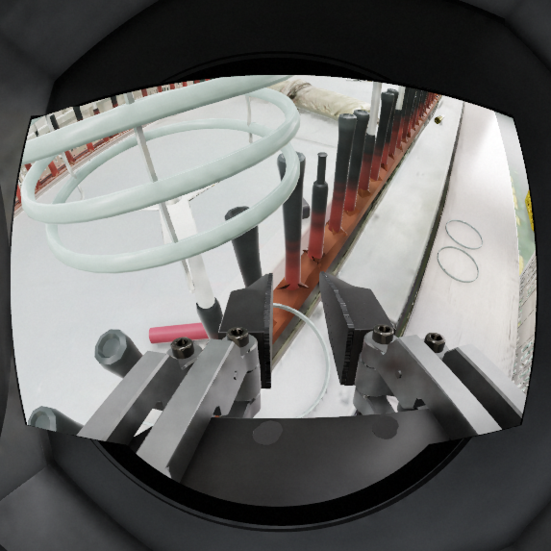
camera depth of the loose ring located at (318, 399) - 255mm
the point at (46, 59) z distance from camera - 11mm
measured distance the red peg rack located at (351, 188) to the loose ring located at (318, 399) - 251mm
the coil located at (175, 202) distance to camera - 124mm
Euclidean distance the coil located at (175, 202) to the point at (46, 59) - 118mm
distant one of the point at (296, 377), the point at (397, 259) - the point at (397, 259)
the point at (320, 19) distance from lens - 14mm
